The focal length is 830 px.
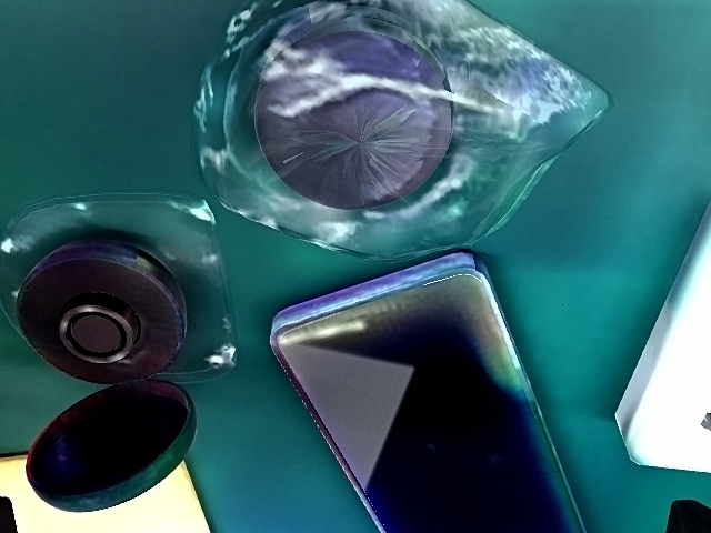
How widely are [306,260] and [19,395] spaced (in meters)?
0.127

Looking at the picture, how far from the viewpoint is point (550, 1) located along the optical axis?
0.762 ft

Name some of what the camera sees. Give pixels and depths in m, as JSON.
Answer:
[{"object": "dark round disc", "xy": [150, 426], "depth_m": 0.279}, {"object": "dark phone", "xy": [447, 434], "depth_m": 0.310}]

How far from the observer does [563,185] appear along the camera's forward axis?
26.5cm

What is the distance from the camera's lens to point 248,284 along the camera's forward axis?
0.287m

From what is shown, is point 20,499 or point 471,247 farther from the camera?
point 20,499

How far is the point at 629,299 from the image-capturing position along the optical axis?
0.953 ft

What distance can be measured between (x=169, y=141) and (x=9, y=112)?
0.157 ft

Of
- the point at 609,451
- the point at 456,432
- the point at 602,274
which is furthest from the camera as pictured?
the point at 609,451

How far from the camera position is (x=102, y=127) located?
253 millimetres

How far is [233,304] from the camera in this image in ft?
0.956

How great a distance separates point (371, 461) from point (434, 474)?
26 mm

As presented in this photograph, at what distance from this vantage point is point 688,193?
267 mm

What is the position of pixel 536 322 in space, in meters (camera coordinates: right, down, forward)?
(0.064, 0.020, 0.296)

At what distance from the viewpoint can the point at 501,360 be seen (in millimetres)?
290

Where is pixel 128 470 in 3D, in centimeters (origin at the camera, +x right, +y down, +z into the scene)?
(-7.1, 6.4, 26.2)

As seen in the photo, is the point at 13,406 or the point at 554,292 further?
the point at 13,406
